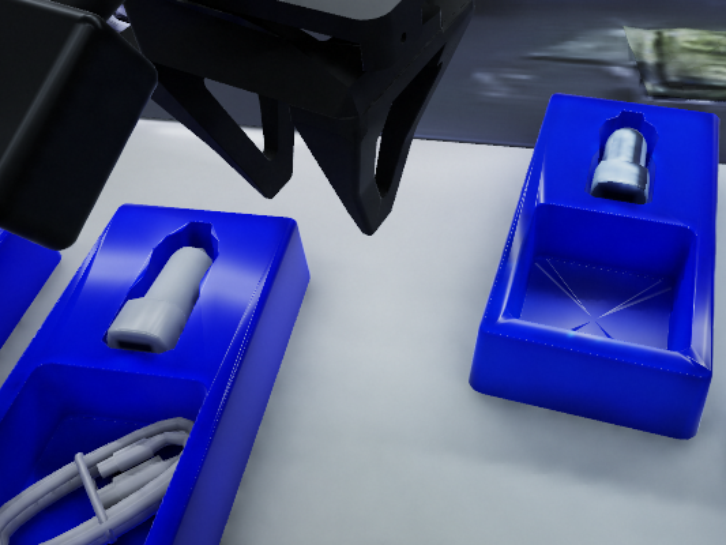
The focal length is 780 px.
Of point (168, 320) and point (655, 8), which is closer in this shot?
point (168, 320)

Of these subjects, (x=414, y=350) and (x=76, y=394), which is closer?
(x=76, y=394)

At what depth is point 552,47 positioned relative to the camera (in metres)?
0.47

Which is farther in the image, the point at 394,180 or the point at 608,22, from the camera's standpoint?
the point at 608,22

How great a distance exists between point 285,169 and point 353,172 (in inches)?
2.97

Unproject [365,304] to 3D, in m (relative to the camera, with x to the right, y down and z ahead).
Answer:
(0.001, 0.013, 0.323)

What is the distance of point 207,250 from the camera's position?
12.83 inches

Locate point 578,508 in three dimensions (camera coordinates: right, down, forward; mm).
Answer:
(70, 77, 252)

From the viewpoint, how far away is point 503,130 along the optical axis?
40.9 cm

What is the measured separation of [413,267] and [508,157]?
0.09 m

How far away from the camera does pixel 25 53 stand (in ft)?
0.46

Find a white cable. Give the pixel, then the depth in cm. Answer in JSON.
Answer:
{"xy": [112, 503], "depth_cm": 25.2}

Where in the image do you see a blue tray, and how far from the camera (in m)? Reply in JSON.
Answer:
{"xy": [583, 289], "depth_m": 0.317}

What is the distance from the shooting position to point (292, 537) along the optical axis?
0.25m

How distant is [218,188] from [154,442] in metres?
0.16

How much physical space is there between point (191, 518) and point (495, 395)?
11.6 cm

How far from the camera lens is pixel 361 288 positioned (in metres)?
0.33

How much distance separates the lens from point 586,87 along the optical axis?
1.428 feet

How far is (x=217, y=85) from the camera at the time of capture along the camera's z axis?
456 mm
